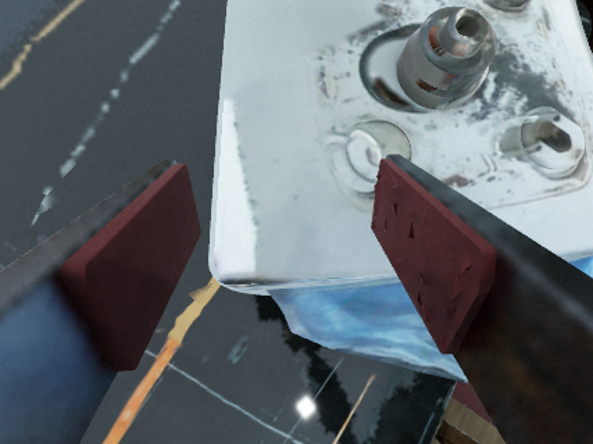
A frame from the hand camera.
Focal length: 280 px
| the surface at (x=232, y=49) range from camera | 14.5 centimetres |
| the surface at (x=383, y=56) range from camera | 13.8 centimetres |
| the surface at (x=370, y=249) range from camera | 12.8 centimetres |
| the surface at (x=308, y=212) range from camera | 12.5 centimetres |
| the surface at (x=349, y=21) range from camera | 13.9 centimetres |
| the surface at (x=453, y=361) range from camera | 17.8 centimetres |
